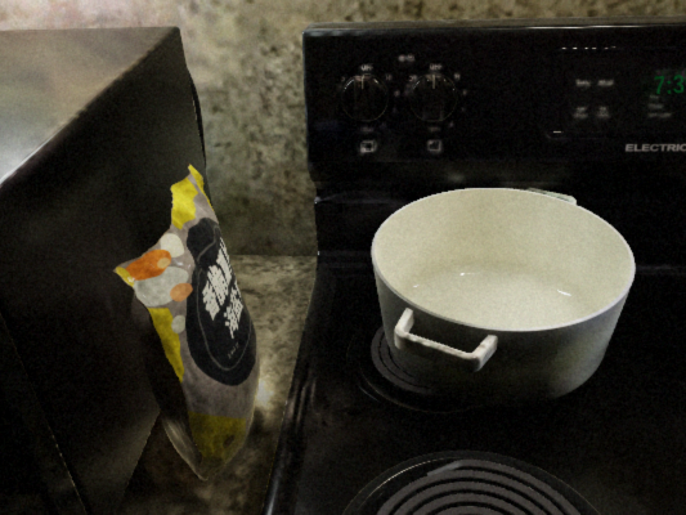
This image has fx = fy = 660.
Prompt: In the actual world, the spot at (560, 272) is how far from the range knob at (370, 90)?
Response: 29.0 cm.

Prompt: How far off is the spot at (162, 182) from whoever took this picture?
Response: 71.0 cm.

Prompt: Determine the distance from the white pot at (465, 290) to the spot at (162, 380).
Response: 35.2 cm.

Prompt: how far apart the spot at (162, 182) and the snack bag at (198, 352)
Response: 23.2 cm.

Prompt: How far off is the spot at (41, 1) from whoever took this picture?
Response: 80.9 cm.

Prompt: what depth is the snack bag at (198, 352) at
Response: 55.7 cm.

